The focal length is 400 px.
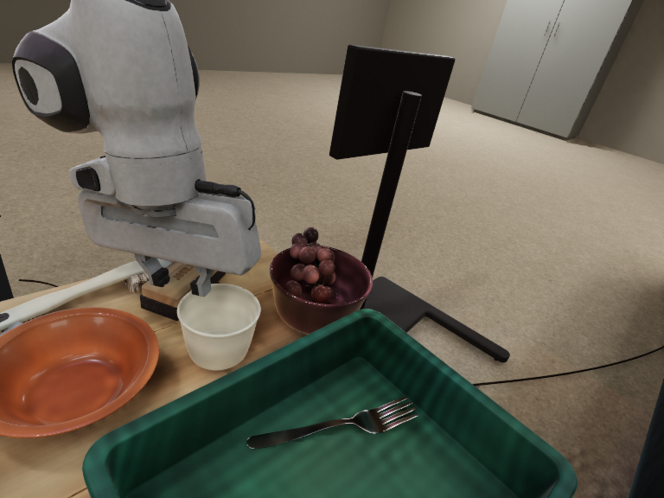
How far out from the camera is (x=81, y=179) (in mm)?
397

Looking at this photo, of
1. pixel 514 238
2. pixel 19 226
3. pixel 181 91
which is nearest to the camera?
pixel 181 91

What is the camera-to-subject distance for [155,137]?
13.84 inches

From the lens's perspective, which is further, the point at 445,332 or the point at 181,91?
the point at 445,332

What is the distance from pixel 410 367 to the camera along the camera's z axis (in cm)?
47.2

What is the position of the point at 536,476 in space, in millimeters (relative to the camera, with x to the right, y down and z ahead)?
(195, 217, 383)

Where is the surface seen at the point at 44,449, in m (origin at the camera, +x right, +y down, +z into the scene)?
(-0.265, 0.184, 0.370)

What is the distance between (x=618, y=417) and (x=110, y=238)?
134.4cm

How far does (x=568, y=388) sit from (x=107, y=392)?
123.9cm

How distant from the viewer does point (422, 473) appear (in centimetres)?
40.7

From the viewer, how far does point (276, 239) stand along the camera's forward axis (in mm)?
1639

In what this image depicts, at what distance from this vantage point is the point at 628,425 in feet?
3.63

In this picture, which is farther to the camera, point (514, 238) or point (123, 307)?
point (514, 238)

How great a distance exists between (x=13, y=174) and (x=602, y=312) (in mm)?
2507

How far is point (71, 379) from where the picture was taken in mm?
431

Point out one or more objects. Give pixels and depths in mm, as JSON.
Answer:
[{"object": "white cup", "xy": [207, 326], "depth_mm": 519}, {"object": "white long-handled brush", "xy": [32, 306], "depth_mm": 490}, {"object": "orange bowl", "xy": [92, 368], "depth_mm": 447}, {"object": "metal fork", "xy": [360, 420], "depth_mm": 439}]

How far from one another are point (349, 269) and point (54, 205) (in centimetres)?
149.3

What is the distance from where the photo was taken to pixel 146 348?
1.414 feet
